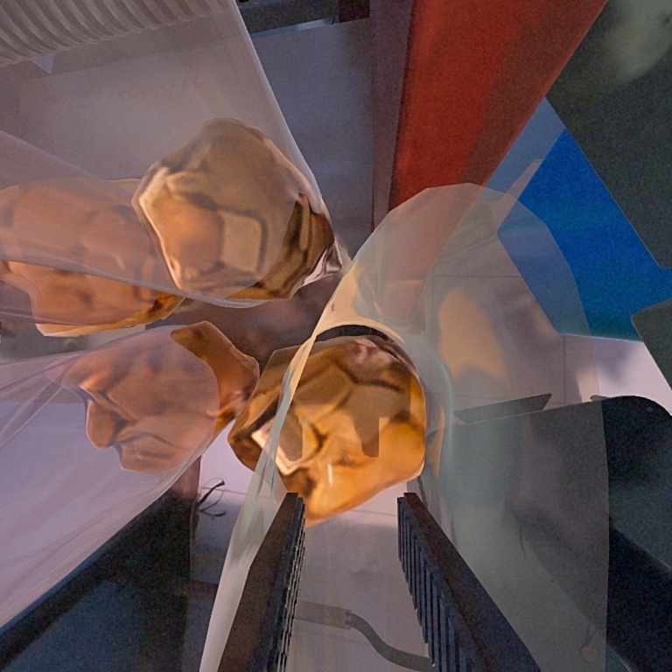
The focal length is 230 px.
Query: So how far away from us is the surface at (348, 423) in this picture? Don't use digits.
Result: Thirteen centimetres
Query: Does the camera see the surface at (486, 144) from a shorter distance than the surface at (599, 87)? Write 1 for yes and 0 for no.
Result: 1
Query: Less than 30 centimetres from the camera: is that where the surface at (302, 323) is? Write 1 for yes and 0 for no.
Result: 1
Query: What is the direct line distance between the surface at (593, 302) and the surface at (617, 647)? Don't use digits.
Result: Sixty centimetres
